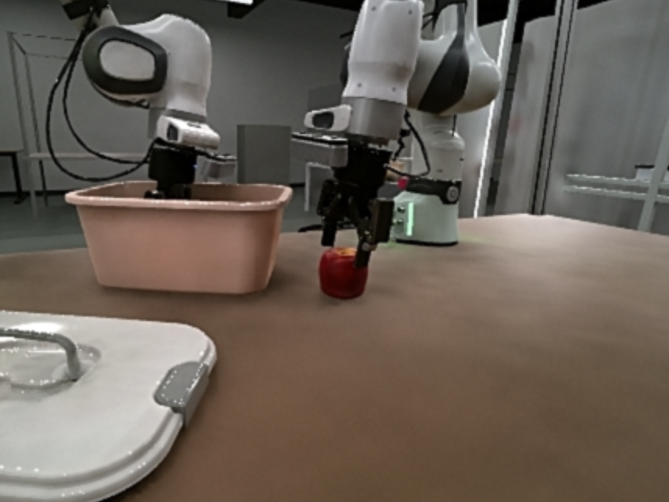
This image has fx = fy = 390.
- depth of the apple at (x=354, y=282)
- About 22.8 in.
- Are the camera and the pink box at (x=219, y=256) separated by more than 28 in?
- No
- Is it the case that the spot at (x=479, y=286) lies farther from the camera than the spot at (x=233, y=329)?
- Yes
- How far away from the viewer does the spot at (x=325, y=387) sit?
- Roughly 15.0 in from the viewpoint.
